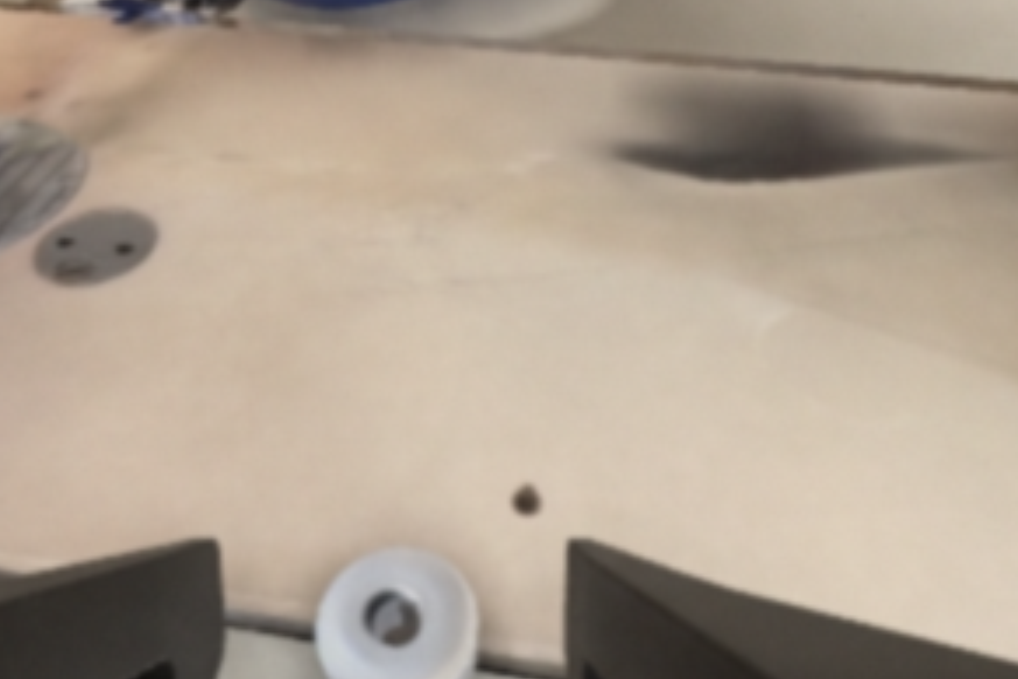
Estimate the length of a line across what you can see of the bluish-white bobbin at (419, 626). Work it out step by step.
Physical span ≈ 2.1 cm
Opposite edges: (325, 674), (475, 599)
Span in the image = sqrt((475 - 325)^2 + (674 - 599)^2) = 168 px
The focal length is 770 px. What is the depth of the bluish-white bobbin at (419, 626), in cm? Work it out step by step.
Depth = focal length * physical span / span in the image = 770 * 2.1 / 168 = 9.6 cm
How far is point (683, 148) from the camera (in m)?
0.19
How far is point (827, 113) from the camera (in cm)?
20.6
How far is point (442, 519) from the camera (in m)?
0.12
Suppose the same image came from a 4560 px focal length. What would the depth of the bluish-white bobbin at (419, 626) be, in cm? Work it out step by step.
Depth = focal length * physical span / span in the image = 4560 * 2.1 / 168 = 57.0 cm
